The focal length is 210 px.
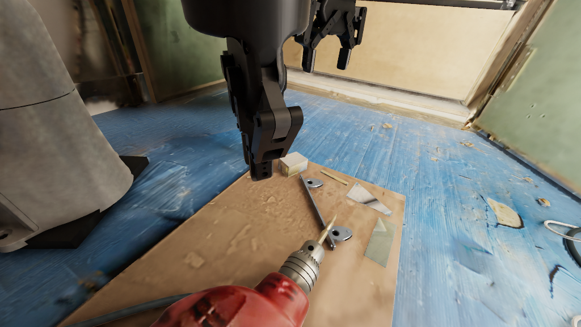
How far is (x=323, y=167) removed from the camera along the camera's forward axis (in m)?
0.377

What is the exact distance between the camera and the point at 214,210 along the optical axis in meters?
0.275

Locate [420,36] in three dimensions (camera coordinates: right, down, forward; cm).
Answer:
(42.0, -41.2, 67.5)

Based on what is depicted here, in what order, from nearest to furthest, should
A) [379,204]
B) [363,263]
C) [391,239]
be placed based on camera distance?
1. [363,263]
2. [391,239]
3. [379,204]

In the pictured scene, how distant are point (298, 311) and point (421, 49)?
84.3 centimetres

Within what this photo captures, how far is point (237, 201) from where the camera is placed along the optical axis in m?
0.292

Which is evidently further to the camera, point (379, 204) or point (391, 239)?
point (379, 204)

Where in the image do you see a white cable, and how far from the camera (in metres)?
[547, 221], 0.329 metres

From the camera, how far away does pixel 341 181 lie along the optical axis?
1.130ft

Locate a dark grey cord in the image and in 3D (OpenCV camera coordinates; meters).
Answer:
[156, 302], at (-0.114, 0.119, 0.179)

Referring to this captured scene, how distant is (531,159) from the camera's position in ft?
1.547

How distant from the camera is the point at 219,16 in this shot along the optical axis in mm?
101

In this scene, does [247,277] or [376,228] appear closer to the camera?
[247,277]

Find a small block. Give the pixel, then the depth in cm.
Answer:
(289, 163), 34.0 cm

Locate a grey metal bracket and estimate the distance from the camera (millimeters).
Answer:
(315, 181), 333 millimeters

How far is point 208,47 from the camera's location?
0.683m

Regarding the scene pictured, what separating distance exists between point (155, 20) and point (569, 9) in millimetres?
919

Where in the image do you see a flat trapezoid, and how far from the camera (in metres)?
(357, 195), 0.322 metres

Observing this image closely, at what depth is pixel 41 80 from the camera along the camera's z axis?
0.204 meters

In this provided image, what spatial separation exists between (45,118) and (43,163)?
49 millimetres

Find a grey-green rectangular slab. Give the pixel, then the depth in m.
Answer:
[381, 239], 0.259 m

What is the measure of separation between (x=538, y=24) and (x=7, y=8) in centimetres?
89.1

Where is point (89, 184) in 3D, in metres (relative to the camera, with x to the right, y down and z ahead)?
(-0.250, 0.026, 0.260)
